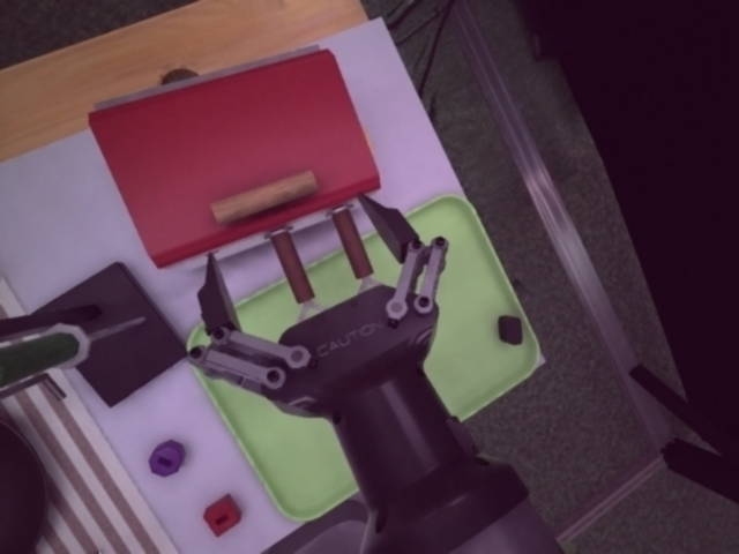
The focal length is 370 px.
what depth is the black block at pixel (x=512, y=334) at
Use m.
The camera is 0.464 m from the black block at pixel (x=512, y=334).
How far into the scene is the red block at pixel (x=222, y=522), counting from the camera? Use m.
Roughly 0.404 m.
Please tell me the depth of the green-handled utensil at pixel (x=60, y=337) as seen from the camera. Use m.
About 0.226 m.
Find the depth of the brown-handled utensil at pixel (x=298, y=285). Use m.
That's 0.345 m.
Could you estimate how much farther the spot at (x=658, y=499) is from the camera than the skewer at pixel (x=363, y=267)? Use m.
The spot at (x=658, y=499) is farther by 0.960 m.
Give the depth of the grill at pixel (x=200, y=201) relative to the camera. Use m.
The camera is 0.297 m from the grill at pixel (x=200, y=201).
